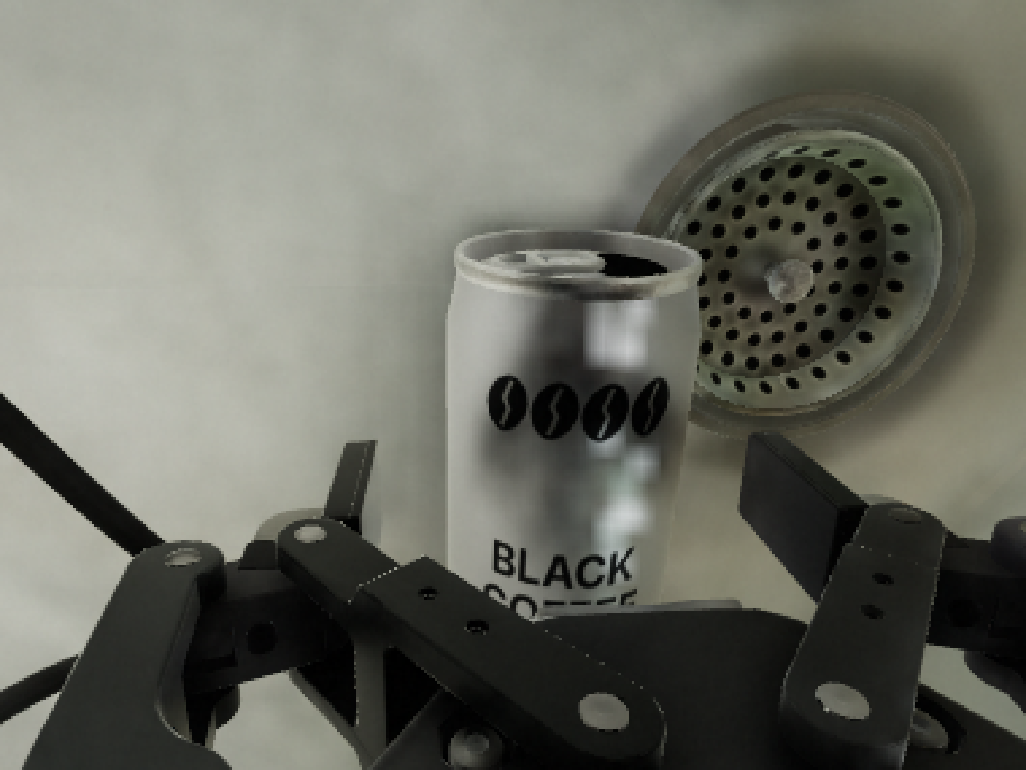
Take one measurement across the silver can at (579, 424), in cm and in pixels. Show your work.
Actual span ≈ 5.3 cm
Edge pixels: (448, 424), (688, 424)
Span in the image = 688 − 448 = 240 px
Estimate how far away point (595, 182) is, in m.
0.174
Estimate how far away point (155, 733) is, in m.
0.068
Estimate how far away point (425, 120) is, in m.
0.165
